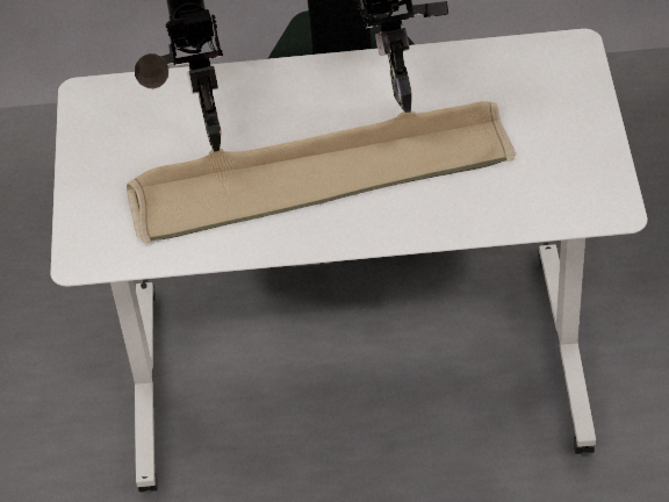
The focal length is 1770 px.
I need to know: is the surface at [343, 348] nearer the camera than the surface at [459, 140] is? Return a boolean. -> false
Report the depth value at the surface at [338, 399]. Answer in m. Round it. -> Measured from the camera, the surface at [338, 399] is 4.3 m away.
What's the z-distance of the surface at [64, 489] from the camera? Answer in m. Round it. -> The camera is separated from the surface at [64, 489] by 4.1 m.
